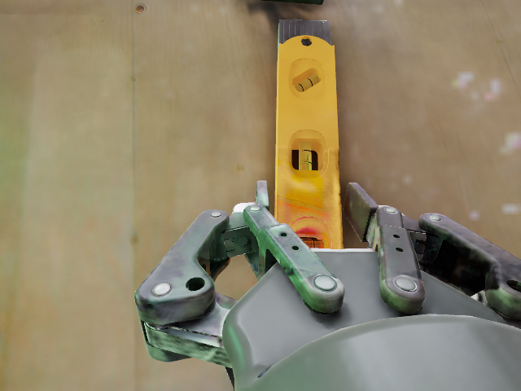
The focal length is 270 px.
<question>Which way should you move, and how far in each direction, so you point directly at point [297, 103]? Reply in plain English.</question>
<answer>Just 0.4 centimetres left and 5.3 centimetres up.</answer>
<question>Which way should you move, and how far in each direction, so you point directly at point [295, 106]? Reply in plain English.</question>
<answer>Just 0.5 centimetres left and 5.1 centimetres up.</answer>
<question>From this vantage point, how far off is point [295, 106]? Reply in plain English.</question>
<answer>I'd say 18.4 centimetres.</answer>
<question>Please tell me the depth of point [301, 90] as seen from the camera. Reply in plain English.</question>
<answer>The camera is 19.4 centimetres from point [301, 90].</answer>
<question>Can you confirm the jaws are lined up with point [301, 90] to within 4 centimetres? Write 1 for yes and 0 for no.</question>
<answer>0</answer>
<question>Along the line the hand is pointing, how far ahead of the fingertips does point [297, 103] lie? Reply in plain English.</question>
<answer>3.2 centimetres from the fingertips.</answer>
